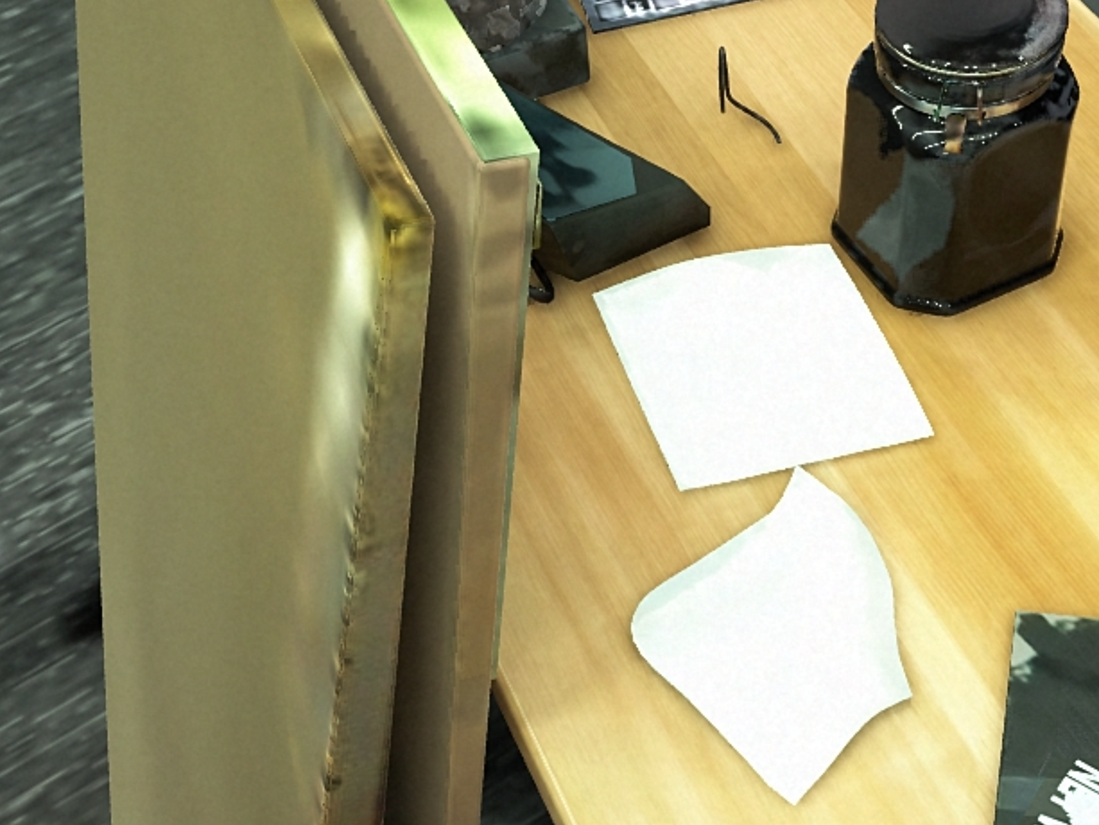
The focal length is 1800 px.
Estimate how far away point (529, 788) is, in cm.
208.1
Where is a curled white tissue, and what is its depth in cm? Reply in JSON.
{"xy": [827, 639], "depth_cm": 97.5}
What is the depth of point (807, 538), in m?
1.017
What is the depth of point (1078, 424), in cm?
105.9
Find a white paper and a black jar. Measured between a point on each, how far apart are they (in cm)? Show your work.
White paper: pixel (746, 363), depth ≈ 110.6 cm
Black jar: pixel (995, 126), depth ≈ 102.3 cm
Gap across the image ≈ 18.2 cm
Depth gap = 110.6 - 102.3 = 8.3 cm
Distance = √(gap across the image² + depth gap²) = √(18.2² + 8.3²) = 20.0 cm
